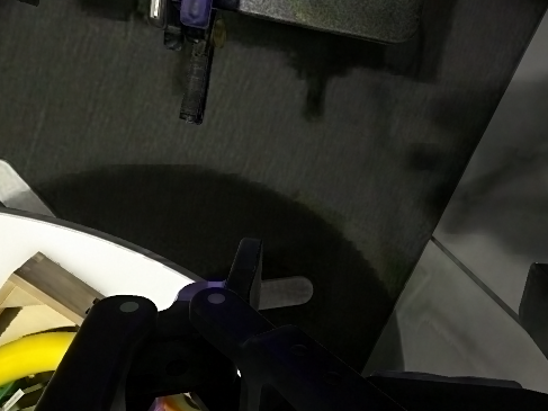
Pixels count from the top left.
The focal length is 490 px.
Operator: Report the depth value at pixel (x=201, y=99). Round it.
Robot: Roughly 0.50m.
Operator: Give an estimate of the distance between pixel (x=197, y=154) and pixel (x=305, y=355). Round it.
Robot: Close to 1.16m.
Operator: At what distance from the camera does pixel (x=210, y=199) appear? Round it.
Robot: It's about 1.25m away.
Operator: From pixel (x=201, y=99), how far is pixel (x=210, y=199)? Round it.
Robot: It's about 0.76m.
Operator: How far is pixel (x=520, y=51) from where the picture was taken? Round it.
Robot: The depth is 1.18m.
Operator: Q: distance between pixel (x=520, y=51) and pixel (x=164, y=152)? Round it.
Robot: Roughly 0.92m in a straight line.
